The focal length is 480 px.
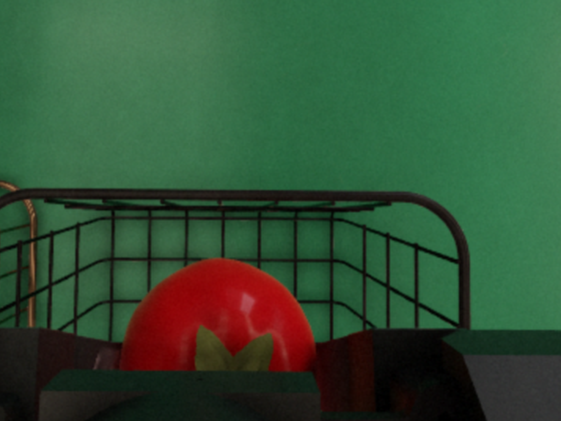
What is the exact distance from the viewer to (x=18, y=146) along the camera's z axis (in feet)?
1.026

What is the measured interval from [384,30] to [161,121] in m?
0.171

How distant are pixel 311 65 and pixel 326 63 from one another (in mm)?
10

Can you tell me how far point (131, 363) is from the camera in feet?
0.536

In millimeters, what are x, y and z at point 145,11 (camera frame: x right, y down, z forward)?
(-96, -141, 308)

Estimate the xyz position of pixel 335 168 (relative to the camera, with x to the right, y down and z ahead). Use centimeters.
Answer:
(3.7, -3.3, 33.8)

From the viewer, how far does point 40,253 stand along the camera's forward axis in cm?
32.5

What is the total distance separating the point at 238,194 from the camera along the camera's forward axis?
0.688 ft

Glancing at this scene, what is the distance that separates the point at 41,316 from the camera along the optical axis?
1.087 ft

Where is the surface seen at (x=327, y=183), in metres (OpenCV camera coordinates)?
(0.031, -0.023, 0.339)

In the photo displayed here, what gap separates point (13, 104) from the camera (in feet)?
1.011

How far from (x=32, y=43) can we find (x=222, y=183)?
0.541ft

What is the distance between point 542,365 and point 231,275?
0.095 meters

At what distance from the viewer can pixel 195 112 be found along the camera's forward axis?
1.057 feet

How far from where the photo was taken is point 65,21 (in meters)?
0.304

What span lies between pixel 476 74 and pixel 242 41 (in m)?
0.168

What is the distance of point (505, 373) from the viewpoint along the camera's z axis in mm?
103
